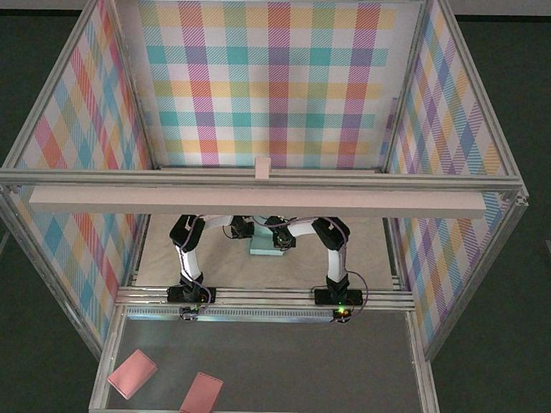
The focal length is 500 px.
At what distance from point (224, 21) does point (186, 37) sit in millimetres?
177

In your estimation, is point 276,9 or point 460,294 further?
point 276,9

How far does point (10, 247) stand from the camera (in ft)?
10.39

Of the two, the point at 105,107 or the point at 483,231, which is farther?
the point at 105,107

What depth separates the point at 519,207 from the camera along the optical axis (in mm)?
1220

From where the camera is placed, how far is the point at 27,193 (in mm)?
1328

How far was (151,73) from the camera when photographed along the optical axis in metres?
2.18

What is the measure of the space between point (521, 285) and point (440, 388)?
2.890ft

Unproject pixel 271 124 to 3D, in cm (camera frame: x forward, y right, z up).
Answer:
(238.7, -1.9, 39.5)

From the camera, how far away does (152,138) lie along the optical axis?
246.5 cm

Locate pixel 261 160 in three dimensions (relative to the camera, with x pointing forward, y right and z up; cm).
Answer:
(123.0, -3.5, 11.5)

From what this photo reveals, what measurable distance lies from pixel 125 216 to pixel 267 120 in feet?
2.60

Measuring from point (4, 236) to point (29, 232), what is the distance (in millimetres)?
1921

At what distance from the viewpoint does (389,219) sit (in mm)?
2423

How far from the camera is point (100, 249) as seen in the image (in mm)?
1875

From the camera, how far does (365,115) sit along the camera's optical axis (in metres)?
2.34

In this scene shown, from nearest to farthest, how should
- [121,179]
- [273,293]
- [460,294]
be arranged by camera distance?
[121,179]
[460,294]
[273,293]
